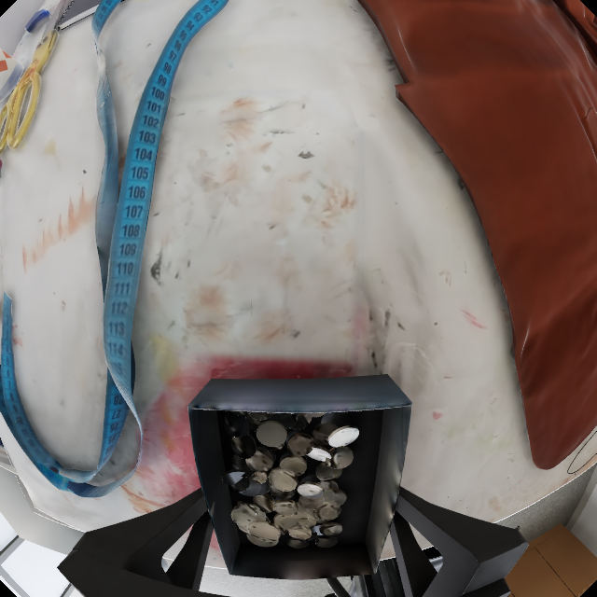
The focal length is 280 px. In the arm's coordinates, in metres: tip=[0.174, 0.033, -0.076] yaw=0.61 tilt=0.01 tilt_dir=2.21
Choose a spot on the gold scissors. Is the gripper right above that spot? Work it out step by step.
Gold scissors: pixel (22, 134)
Spot straight below the gripper: (301, 489)
Offset right in the image ≈ -0.219 m
Offset up in the image ≈ 0.224 m
Image right, in the arm's axes = (cos(yaw), sin(yaw)) = (cos(0.61), sin(0.61)) = (0.820, 0.573)
Image up, in the arm's axes = (-sin(yaw), cos(yaw)) = (-0.573, 0.820)
Move = offset right × image right + offset up × image up = -0.219 × (0.820, 0.573) + 0.224 × (-0.573, 0.820) = (-0.308, 0.058) m
New position = tip + move = (0.174, 0.033) + (-0.308, 0.058) = (-0.134, 0.091) m
Length of the move = √((-0.308)² + 0.058²) = 0.313 m
Lined up (within 0.02 m)? 0.313 ≥ 0.02, so no
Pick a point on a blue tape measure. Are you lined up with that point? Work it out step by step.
Blue tape measure: pixel (123, 251)
Spot straight below the gripper: (301, 489)
Offset right in the image ≈ -0.091 m
Offset up in the image ≈ 0.118 m
Image right, in the arm's axes = (cos(yaw), sin(yaw)) = (cos(0.61), sin(0.61)) = (0.820, 0.573)
Image up, in the arm's axes = (-sin(yaw), cos(yaw)) = (-0.573, 0.820)
Move = offset right × image right + offset up × image up = -0.091 × (0.820, 0.573) + 0.118 × (-0.573, 0.820) = (-0.142, 0.045) m
New position = tip + move = (0.174, 0.033) + (-0.142, 0.045) = (0.032, 0.078) m
Length of the move = √((-0.142)² + 0.045²) = 0.149 m
Lined up (within 0.02 m)? 0.149 ≥ 0.02, so no
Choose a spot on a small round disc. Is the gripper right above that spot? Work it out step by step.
Small round disc: pixel (348, 437)
Spot straight below the gripper: (301, 489)
Offset right in the image ≈ 0.022 m
Offset up in the image ≈ 0.033 m
Image right, in the arm's axes = (cos(yaw), sin(yaw)) = (cos(0.61), sin(0.61)) = (0.820, 0.573)
Image up, in the arm's axes = (-sin(yaw), cos(yaw)) = (-0.573, 0.820)
Move = offset right × image right + offset up × image up = 0.022 × (0.820, 0.573) + 0.033 × (-0.573, 0.820) = (-0.001, 0.040) m
New position = tip + move = (0.174, 0.033) + (-0.001, 0.040) = (0.173, 0.073) m
Length of the move = √((-0.001)² + 0.040²) = 0.040 m
Lined up (within 0.02 m)? 0.040 ≥ 0.02, so no
